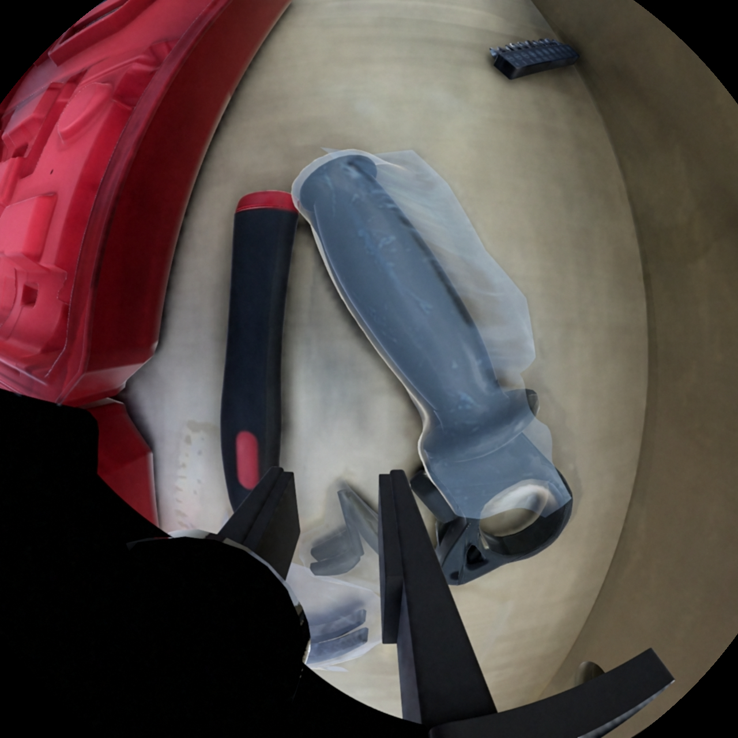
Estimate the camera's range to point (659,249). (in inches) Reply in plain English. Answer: Looks like 3.9 in.
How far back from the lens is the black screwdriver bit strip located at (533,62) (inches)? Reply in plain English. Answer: It's about 3.7 in away.
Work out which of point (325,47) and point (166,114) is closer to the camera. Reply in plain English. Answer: Point (166,114) is the nearer one.
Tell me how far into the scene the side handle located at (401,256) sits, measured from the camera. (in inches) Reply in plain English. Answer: Approximately 3.3 in.
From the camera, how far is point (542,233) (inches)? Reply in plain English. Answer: Roughly 4.5 in from the viewpoint.
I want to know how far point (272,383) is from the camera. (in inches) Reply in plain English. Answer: Approximately 4.1 in.
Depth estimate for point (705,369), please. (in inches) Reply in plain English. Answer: About 3.1 in from the camera.
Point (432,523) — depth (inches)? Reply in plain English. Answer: Estimated at 4.9 in.
